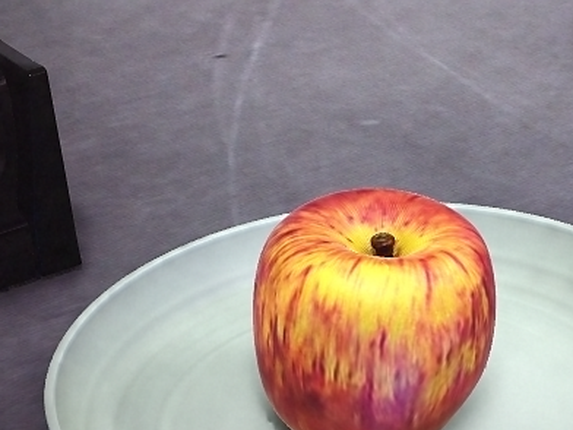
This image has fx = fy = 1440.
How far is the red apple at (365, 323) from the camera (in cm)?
40.5
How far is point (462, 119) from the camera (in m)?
0.649
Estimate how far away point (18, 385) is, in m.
0.470
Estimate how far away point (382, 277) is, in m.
0.384
